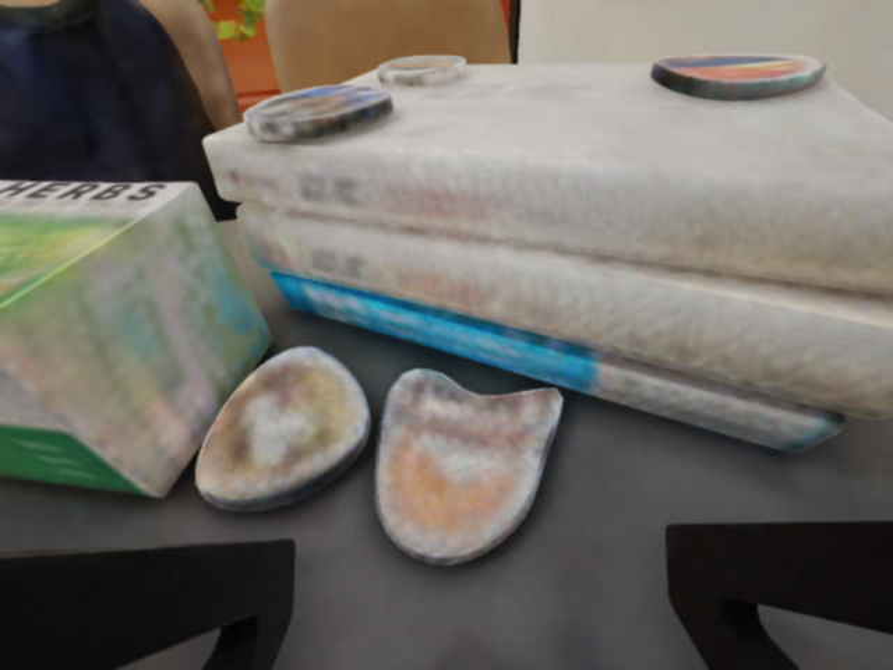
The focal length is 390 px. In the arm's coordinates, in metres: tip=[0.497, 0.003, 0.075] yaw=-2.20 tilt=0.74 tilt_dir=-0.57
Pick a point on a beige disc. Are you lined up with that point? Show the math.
Beige disc: at (303, 401)
Where the gripper would land if lowered vertically: (479, 616)
Offset right in the picture ≈ -0.061 m
Offset up in the picture ≈ 0.065 m
Picture right, in the arm's axes = (cos(yaw), sin(yaw)) = (cos(-2.20), sin(-2.20)) = (-0.589, -0.808)
Picture up, in the arm's axes = (-sin(yaw), cos(yaw)) = (0.808, -0.589)
Move = offset right × picture right + offset up × picture up = -0.061 × (-0.589, -0.808) + 0.065 × (0.808, -0.589) = (0.088, 0.011) m
Target = tip + move = (0.497, 0.003) + (0.088, 0.011) = (0.585, 0.014) m
Distance to move = √(0.088² + 0.011²) = 0.089 m
Lined up (within 0.02 m)? 0.089 ≥ 0.02, so no
